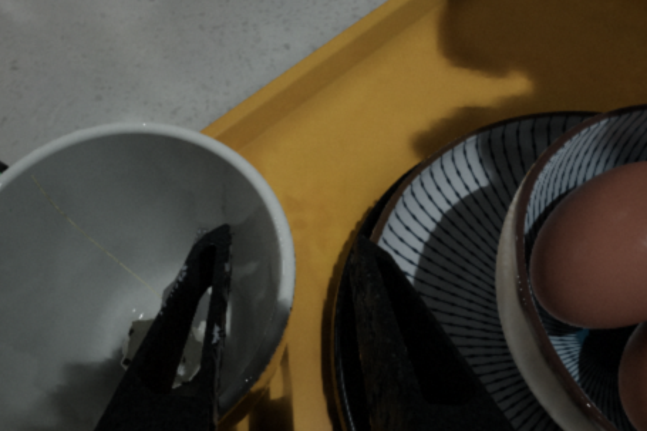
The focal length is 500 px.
Operator: Exercise: find the lateral displacement from the fingertips to pixel (x=199, y=115). Give it in millimetres. Format: JSON Use signs: + is right.
Robot: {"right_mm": -41}
Operator: how far is the brown egg seen at (x=582, y=249) away from the gripper tips
Give it in millimetres. Format: JSON
Robot: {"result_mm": 87}
Operator: Pixel (x=209, y=117): still ahead of the fingertips after they advance 280 millimeters in the direction they face? Format: JSON
Robot: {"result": false}
Operator: i need the depth for pixel (x=199, y=115)
Give it in millimetres. Format: JSON
Robot: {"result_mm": 267}
Operator: Pixel (x=209, y=117) left of the gripper? Format: JSON
Robot: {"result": true}
Operator: What forward distance along the gripper's axis separates the fingertips from pixel (x=536, y=195) in millimetres? Format: JSON
Robot: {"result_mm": 40}
Operator: Left of the end effector or right of it, where's pixel (x=536, y=195)? Format: JSON
Robot: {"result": "right"}
